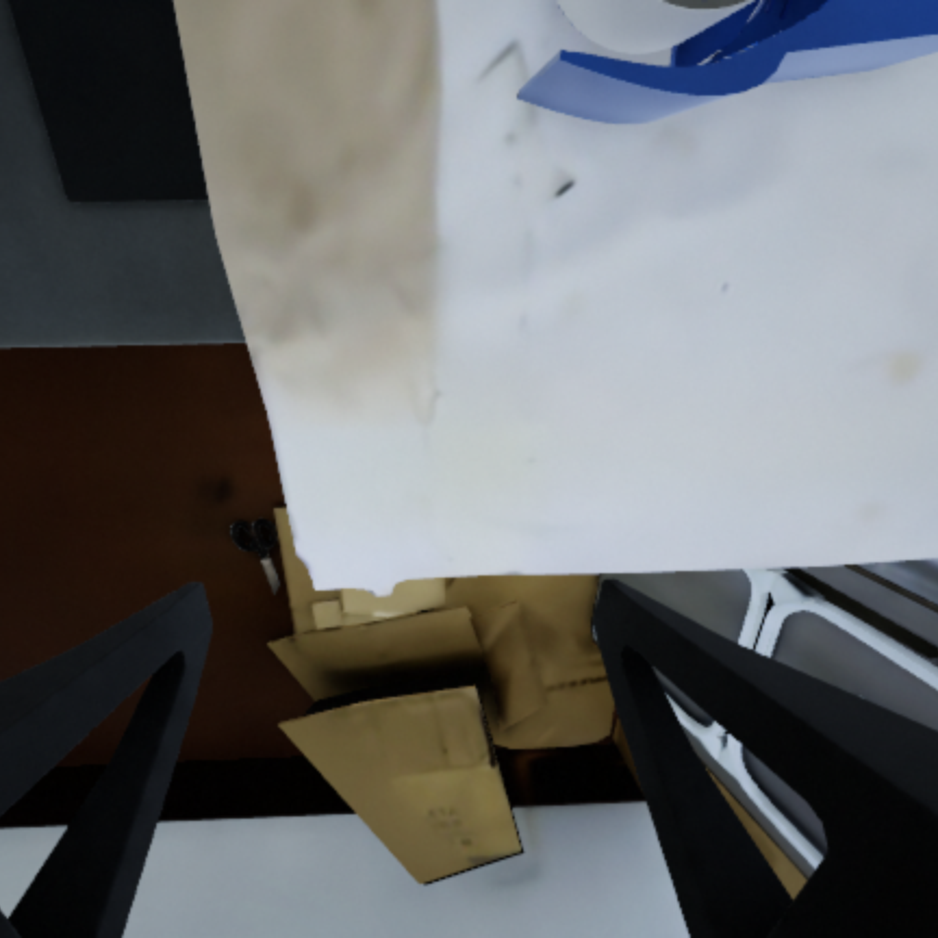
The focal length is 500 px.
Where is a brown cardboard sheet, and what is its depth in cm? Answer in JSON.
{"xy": [344, 648], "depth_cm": 98.4}
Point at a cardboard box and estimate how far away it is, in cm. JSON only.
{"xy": [422, 793], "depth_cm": 85.5}
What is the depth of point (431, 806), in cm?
85.9
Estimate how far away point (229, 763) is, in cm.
114.7
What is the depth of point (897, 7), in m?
0.136
